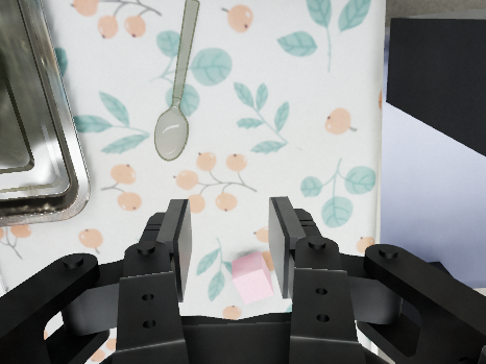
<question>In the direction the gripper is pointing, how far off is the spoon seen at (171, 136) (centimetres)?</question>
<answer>about 24.8 cm</answer>
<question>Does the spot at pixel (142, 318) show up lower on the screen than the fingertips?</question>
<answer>yep</answer>
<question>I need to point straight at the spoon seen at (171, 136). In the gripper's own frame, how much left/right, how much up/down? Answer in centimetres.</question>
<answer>left 5.0 cm; down 2.3 cm</answer>
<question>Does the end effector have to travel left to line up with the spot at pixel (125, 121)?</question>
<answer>yep</answer>
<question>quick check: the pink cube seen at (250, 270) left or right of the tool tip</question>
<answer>right</answer>
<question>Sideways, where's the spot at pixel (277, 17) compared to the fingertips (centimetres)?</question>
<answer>right 4.6 cm</answer>
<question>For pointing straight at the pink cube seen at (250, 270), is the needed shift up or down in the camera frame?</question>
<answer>down</answer>
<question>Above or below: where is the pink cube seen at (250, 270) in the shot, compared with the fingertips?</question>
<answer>below</answer>
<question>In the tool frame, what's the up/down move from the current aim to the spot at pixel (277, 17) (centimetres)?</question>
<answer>up 7.7 cm</answer>
